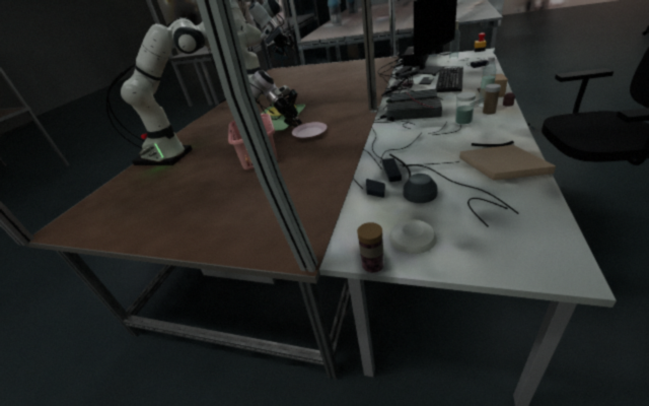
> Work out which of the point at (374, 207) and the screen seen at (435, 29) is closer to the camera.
point at (374, 207)
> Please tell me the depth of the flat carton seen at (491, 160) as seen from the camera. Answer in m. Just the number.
1.17
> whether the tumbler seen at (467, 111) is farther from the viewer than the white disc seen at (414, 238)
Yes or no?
Yes.
